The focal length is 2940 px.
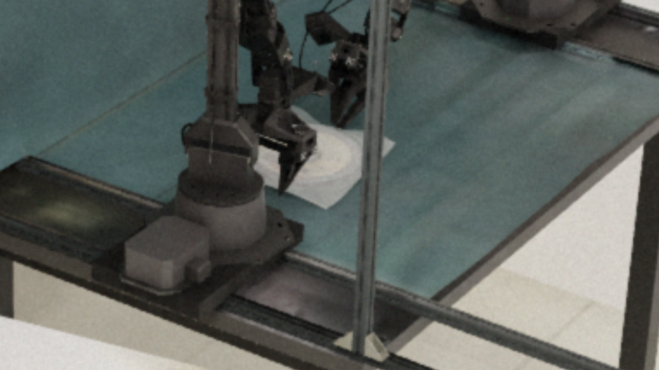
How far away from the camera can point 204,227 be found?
413.8 centimetres

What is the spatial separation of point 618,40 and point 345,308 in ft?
3.27

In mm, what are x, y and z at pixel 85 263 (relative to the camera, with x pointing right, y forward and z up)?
(-350, 4212, -113)

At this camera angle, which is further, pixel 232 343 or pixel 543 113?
pixel 543 113

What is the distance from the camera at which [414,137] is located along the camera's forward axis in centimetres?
458.7

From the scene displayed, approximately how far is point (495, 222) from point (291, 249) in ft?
1.09

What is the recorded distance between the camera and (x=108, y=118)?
4.59 m

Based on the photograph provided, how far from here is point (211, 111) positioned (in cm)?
413.4

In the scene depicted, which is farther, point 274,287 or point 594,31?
point 594,31

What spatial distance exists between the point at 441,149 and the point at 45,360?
0.83 metres

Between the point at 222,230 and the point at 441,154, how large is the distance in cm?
51.5

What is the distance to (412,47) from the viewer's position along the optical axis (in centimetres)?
485.8

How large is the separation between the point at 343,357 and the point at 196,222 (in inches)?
12.10

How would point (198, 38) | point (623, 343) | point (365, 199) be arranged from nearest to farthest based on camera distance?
1. point (365, 199)
2. point (198, 38)
3. point (623, 343)

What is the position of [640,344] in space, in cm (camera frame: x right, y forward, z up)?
(54.5, 515.5, -28.0)

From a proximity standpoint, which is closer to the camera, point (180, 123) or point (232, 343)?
point (232, 343)

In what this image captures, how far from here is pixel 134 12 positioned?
182.23 inches

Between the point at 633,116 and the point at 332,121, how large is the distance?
0.50m

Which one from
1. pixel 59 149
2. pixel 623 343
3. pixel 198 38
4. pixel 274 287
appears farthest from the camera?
pixel 623 343

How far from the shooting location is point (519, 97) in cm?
472.0

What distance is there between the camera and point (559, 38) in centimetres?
483.5

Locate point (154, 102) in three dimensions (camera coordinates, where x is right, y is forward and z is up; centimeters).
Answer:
(-27.6, 464.7, 13.0)

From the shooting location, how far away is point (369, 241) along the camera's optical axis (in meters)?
3.91
